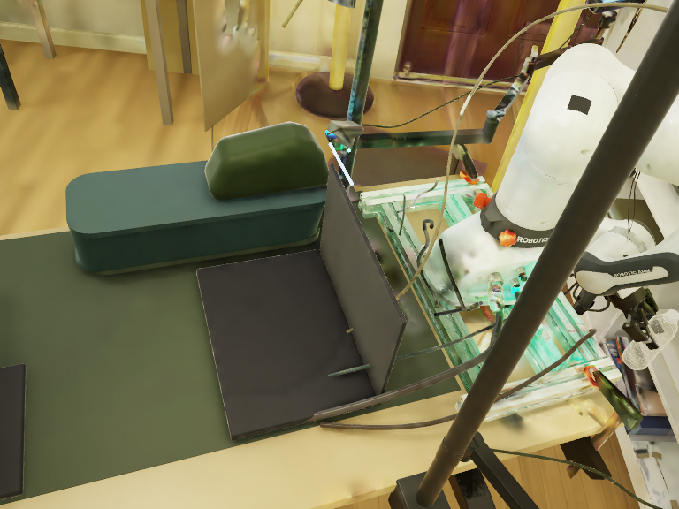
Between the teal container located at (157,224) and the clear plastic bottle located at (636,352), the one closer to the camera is the teal container.
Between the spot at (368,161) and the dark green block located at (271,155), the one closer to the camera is the dark green block located at (271,155).
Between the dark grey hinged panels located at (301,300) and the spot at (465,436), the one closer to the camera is the spot at (465,436).
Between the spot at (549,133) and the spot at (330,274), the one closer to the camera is the spot at (549,133).
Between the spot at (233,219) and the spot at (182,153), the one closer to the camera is the spot at (233,219).
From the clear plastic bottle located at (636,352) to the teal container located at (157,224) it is 112.2 cm.
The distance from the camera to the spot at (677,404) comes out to 145.6 cm.
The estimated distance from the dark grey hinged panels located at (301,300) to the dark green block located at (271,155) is 24.8 cm.
